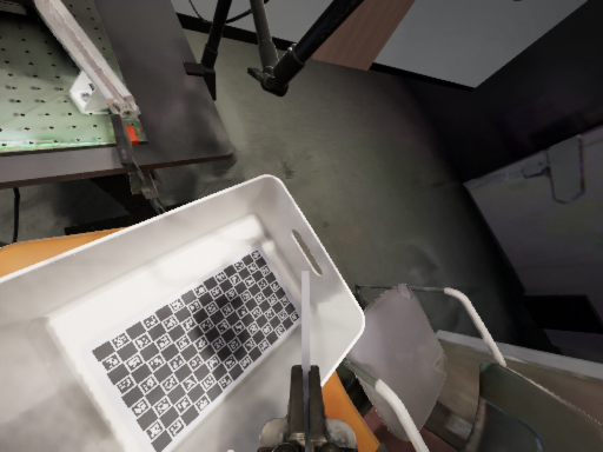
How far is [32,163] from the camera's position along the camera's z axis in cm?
27.1

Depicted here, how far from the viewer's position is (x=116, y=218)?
2.713 ft

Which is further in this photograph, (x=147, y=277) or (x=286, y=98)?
(x=286, y=98)

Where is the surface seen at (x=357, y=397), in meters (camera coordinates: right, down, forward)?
(0.345, 1.058, 1.106)

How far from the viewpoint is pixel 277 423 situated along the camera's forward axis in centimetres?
8.1

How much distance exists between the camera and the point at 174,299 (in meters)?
0.313

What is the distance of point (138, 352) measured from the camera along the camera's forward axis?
0.278 metres

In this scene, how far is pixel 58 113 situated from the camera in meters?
0.294

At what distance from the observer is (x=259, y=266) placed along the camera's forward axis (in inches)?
15.25

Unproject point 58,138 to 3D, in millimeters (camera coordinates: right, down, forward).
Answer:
(-387, -140, 285)

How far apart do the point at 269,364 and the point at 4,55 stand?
674 mm

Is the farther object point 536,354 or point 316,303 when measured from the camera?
point 536,354

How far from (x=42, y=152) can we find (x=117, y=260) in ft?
0.747

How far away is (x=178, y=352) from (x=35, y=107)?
45.5 centimetres

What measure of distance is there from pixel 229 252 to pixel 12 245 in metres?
0.305

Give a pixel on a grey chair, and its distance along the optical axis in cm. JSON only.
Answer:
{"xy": [504, 416], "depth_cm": 63.4}

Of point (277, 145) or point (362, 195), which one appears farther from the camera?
point (362, 195)

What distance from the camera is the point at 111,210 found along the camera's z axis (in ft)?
2.951
